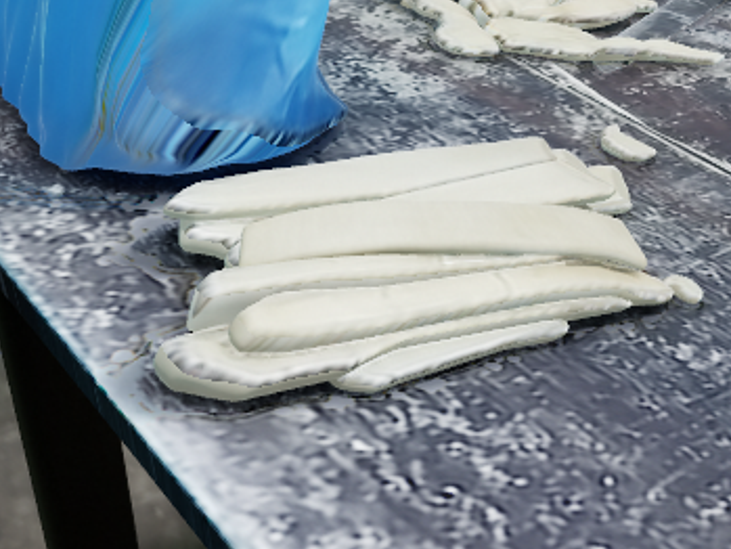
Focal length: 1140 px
From this vantage point, how far off is the knife near [692, 5]?
Options: 30.9 inches | 12.4 inches | 19.6 inches | 7.8 inches
=> 30.9 inches
what is distance of the surface at [719, 350] to the camera
Options: 17.9 inches | 49.2 inches | 29.7 inches | 10.8 inches
=> 17.9 inches
Is the surface at [319, 359] further back in the scene than the surface at [518, 110]?
Options: No | Yes
=> No
Distance from the surface at [518, 110] to the knife near [692, 5]?
Options: 6.0 inches | 12.5 inches | 8.7 inches
=> 8.7 inches
In this photo, does the surface at [239, 3] lie less than 50 inches from the point the shot was taken from?
Options: Yes | No
=> Yes
